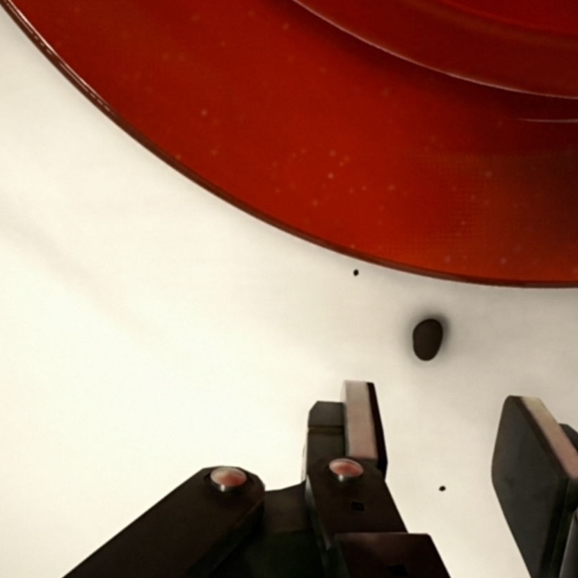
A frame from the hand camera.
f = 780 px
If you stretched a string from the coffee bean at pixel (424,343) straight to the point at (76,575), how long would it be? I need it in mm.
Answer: My estimate is 128 millimeters.
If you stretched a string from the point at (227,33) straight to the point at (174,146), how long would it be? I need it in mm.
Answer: My estimate is 23 millimeters.
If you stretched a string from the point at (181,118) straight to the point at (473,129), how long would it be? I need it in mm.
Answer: My estimate is 58 millimeters.
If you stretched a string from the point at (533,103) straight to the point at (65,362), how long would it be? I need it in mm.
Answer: My estimate is 137 millimeters.
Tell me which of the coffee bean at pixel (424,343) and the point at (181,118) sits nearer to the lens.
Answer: The point at (181,118), by the look of it.
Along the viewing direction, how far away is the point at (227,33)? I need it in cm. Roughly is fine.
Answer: About 15 centimeters.
